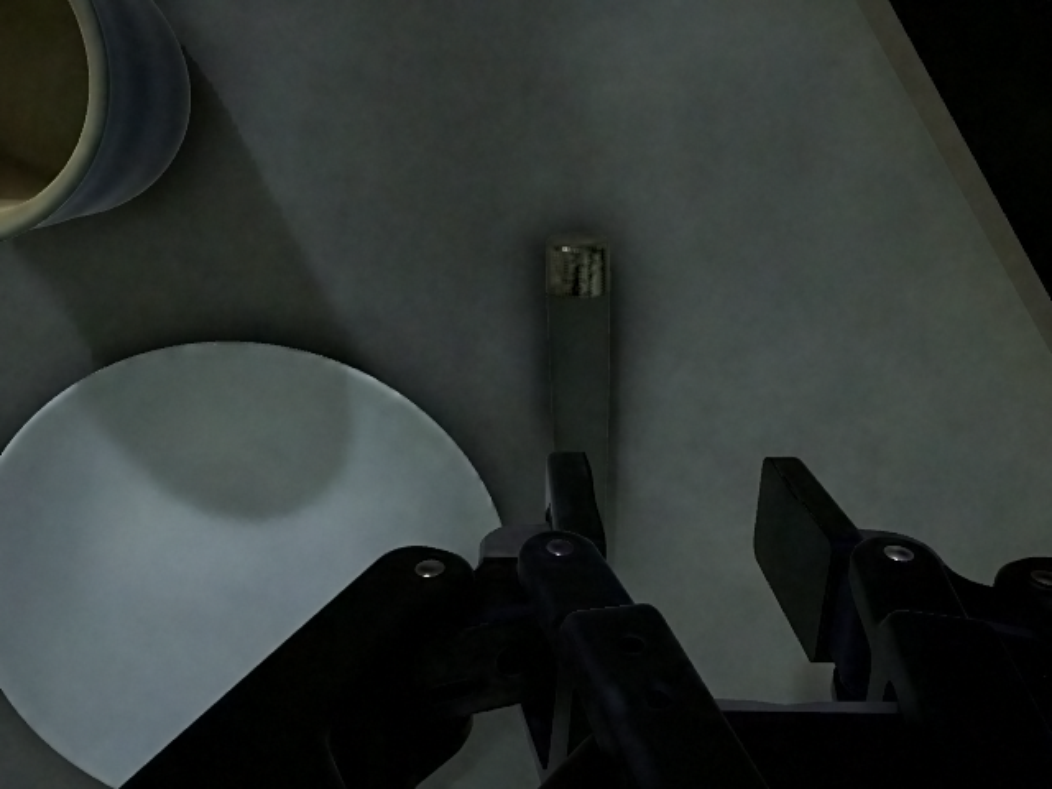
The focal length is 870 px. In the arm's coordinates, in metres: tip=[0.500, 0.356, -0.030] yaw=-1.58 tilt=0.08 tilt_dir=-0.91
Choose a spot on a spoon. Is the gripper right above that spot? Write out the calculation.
Spoon: at (569, 364)
Spot straight below the gripper: (608, 396)
Error right in the image ≈ -0.012 m
Error up in the image ≈ 0.012 m
Image right, in the arm's axes = (cos(yaw), sin(yaw)) = (cos(-1.58), sin(-1.58)) = (-0.009, -1.000)
Image up, in the arm's axes = (-sin(yaw), cos(yaw)) = (1.000, -0.009)
Move = error right · image right + error up · image up = -0.012 · (-0.009, -1.000) + 0.012 · (1.000, -0.009) = (0.012, 0.012) m
New position = tip + move = (0.500, 0.356) + (0.012, 0.012) = (0.512, 0.368) m
Distance to move = √(0.012² + 0.012²) = 0.017 m
Lined up (within 0.02 m)? 0.017 < 0.02, so yes
